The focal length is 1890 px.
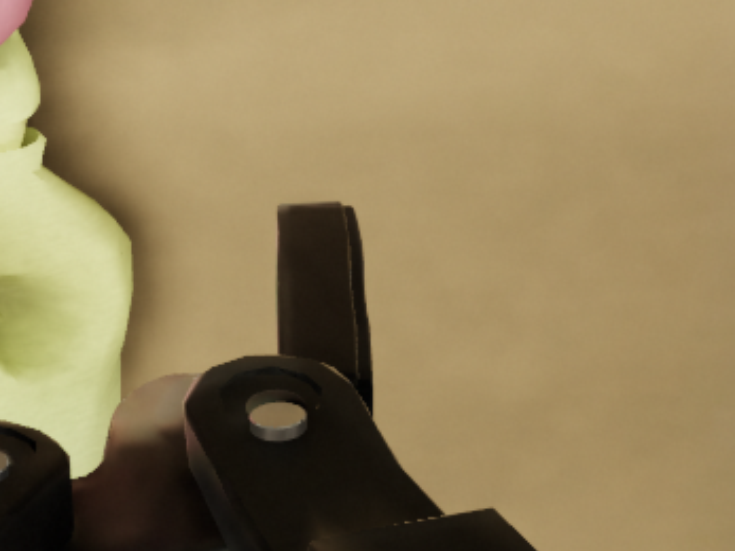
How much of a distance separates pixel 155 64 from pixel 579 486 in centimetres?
12.2

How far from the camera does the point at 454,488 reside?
0.379 m

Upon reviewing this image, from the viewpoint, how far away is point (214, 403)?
0.120 m

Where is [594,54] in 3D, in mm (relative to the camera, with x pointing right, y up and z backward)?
(41, 40, -343)

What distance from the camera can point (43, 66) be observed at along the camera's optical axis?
33.5 centimetres

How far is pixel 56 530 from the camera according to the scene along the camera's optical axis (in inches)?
4.69

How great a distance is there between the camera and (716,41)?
0.344 metres

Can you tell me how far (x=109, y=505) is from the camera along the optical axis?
0.125 meters

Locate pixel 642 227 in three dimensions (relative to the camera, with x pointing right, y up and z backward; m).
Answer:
(0.052, 0.009, -0.359)

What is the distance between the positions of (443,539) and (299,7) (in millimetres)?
245

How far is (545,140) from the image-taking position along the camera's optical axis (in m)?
0.349

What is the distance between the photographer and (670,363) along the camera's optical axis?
37.2 cm

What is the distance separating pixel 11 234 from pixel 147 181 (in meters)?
0.028

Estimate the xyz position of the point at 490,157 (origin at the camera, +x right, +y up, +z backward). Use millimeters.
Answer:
(23, 22, -350)

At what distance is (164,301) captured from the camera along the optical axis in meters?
0.356

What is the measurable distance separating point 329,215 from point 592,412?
0.728 feet
